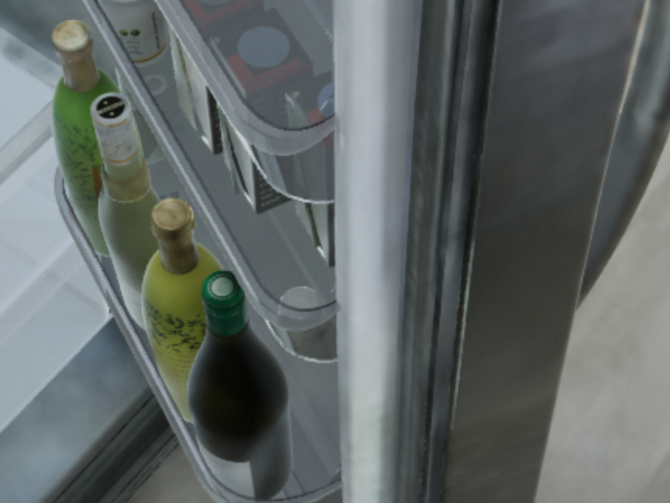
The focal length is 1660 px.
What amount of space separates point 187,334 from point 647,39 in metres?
0.438

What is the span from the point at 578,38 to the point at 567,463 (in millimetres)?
1263

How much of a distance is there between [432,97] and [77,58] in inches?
18.50

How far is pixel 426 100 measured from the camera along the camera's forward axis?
835 millimetres

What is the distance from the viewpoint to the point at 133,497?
198.2 centimetres

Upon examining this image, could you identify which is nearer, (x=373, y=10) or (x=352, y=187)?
(x=373, y=10)

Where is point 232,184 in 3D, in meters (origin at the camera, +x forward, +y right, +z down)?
(1.128, -0.069, -0.045)

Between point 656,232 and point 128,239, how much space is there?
1.106 metres

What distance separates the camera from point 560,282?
3.392 ft

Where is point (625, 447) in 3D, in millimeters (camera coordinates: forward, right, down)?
(2032, 356, 240)

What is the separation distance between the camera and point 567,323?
42.86 inches

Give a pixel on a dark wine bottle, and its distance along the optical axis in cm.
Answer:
[243,405], 116.9 cm

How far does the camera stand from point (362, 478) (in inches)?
47.77

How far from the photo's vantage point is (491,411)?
3.756ft

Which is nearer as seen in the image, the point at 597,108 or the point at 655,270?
the point at 597,108

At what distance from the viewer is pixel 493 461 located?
1222mm

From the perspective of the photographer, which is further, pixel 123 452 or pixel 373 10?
pixel 123 452

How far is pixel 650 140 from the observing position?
96.9 centimetres
